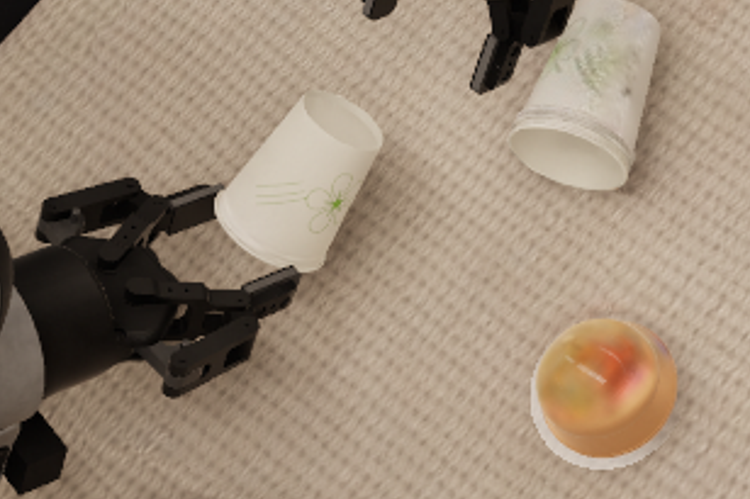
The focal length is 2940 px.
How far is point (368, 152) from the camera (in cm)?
162.4
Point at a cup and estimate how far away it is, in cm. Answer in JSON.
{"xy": [578, 144], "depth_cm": 168.9}
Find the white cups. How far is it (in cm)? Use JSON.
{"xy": [597, 40], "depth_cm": 165.7}
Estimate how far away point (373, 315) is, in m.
1.67
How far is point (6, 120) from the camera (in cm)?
178.3
